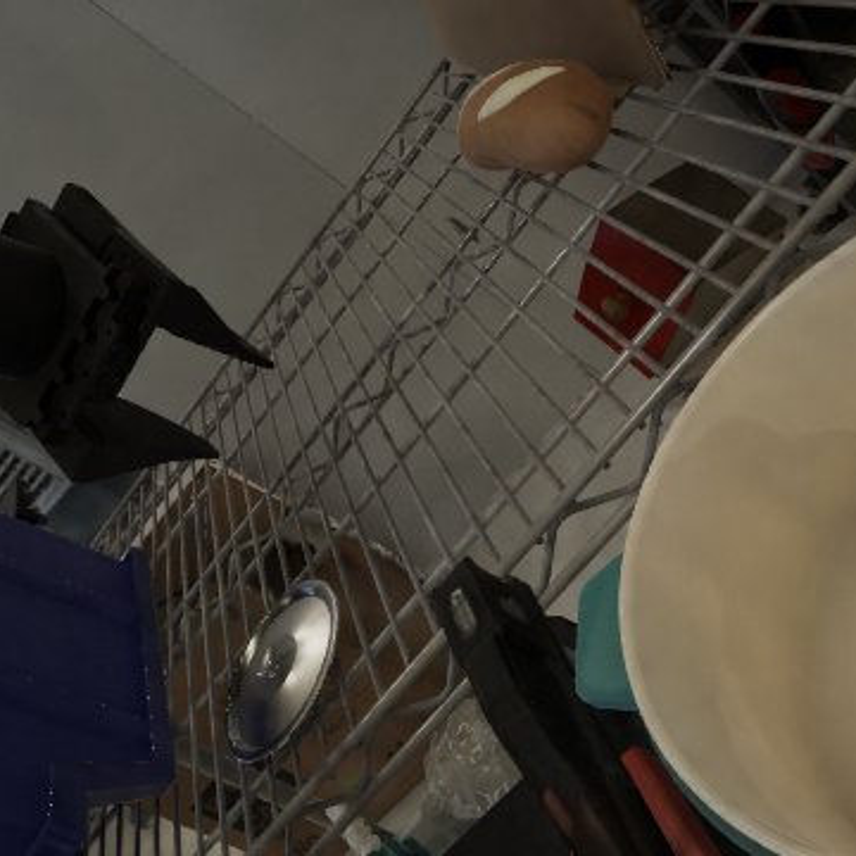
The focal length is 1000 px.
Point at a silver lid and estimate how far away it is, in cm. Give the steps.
Position in the image: (267, 690)
Endpoints: (237, 758), (325, 582)
Size in pixels = sqrt((325 - 237)^2 + (758 - 582)^2) = 197 px
True size: about 9.7 cm
Depth = focal length * true size / size in pixels = 1000 * 9.7 / 197 = 49.2 cm
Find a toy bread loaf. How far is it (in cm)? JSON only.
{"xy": [543, 101], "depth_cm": 49.6}
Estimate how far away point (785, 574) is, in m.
0.221
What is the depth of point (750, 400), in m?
0.213
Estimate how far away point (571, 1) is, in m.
0.527
